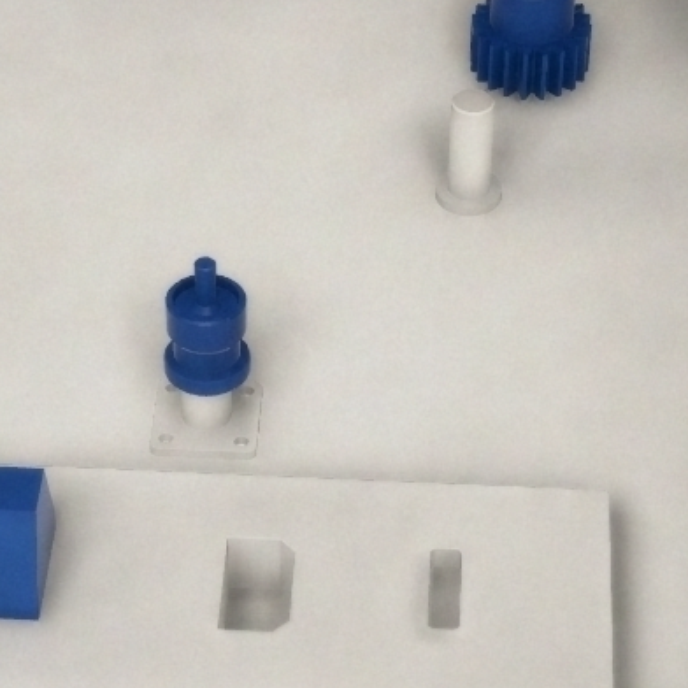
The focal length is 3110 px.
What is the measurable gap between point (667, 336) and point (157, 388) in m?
0.088

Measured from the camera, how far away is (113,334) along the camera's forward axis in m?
0.531

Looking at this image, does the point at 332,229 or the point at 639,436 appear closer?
the point at 639,436

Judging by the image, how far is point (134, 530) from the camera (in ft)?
1.585

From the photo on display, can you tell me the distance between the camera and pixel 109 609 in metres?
0.470

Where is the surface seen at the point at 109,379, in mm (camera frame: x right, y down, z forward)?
(-39, 6, 522)

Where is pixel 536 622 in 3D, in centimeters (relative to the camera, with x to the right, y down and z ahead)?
(2.9, 4.2, 46.9)

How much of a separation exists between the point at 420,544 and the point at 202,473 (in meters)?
0.038

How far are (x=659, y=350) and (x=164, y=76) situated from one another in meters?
0.117

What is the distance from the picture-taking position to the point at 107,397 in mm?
519

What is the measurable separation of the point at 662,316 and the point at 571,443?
3.7cm

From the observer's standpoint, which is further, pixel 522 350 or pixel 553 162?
pixel 553 162

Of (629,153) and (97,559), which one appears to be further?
(629,153)

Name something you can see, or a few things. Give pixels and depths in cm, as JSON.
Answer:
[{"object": "blue stepped cylinder", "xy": [200, 313], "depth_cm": 49.6}, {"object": "blue toothed cylinder", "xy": [557, 53], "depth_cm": 57.6}, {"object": "blue small peg", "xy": [32, 525], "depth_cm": 46.1}]

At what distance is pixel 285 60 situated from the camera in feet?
1.944

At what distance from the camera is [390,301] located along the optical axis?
1.768ft

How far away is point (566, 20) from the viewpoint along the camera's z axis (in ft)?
1.890

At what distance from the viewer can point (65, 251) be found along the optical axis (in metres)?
0.548
